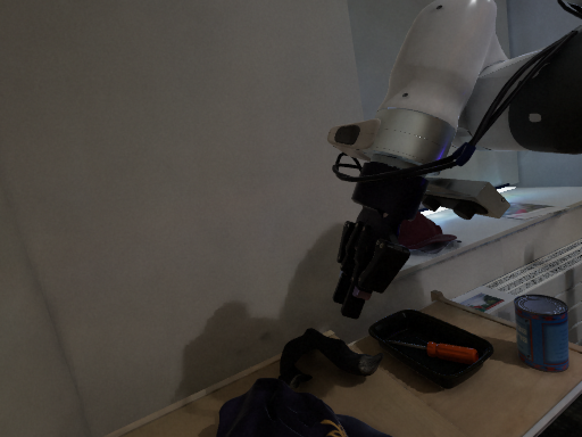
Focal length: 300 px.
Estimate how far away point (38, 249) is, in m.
0.550
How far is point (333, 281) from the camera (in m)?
0.807
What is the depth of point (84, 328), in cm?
59.0
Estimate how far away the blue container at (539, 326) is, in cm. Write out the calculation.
Physical span ≈ 13.3 cm
Edges: (540, 294), (542, 370)
Span in the image = √((542 - 540)² + (370 - 294)²) = 76 px
Depth = focal length × physical span / span in the image = 300 × 13.3 / 76 = 52.5 cm
